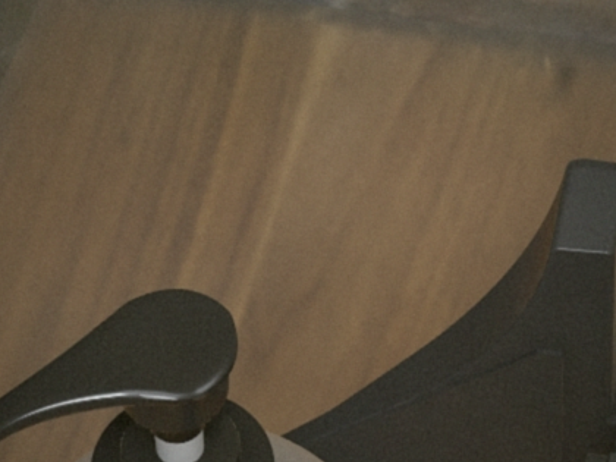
Depth-wise, pixel column 211, row 228 exceeds pixel column 556, row 443 by 28.0 centimeters.
In this image, the depth of pixel column 546, row 18 is roughly 90.8 centimeters.
In the depth comparison of pixel column 12, row 407 and pixel column 277, row 392, the closer one is pixel column 12, row 407.
From the lens, pixel column 559, row 71 is about 89.7 centimeters away.
